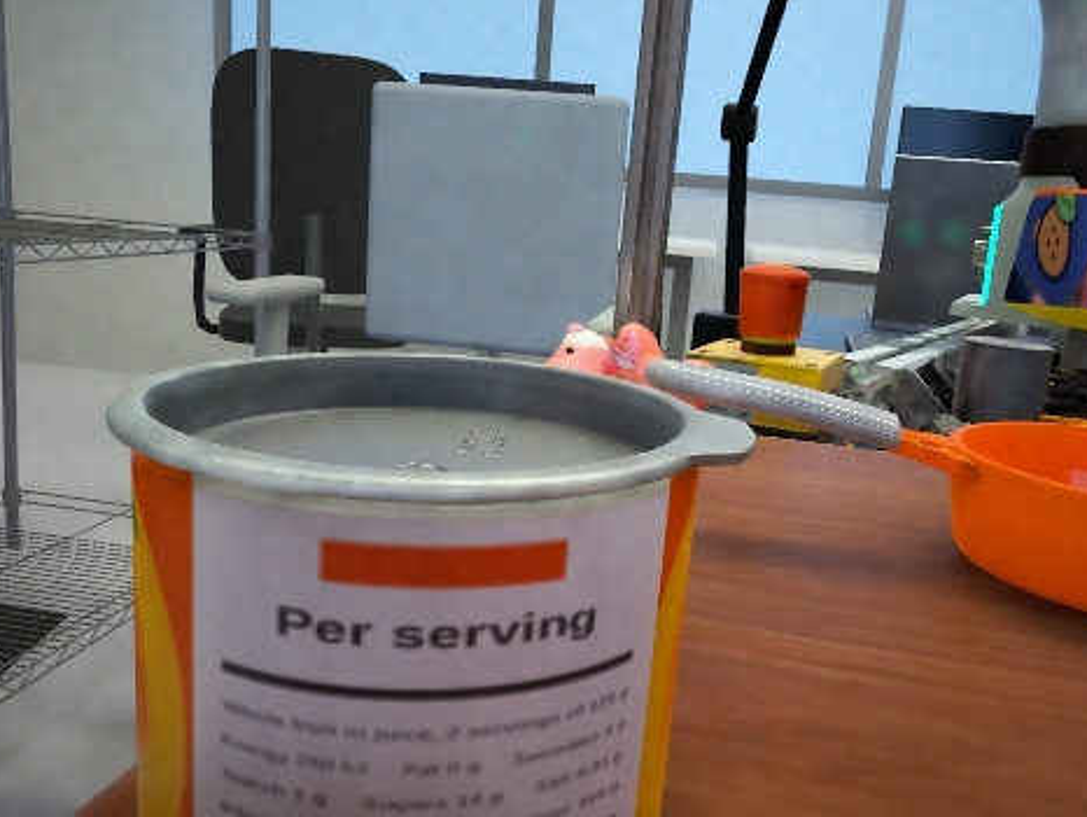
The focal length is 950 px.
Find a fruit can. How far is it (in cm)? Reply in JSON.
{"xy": [530, 412], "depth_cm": 13.9}
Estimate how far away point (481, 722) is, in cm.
8.6
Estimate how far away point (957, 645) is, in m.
0.192
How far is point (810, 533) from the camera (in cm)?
25.3
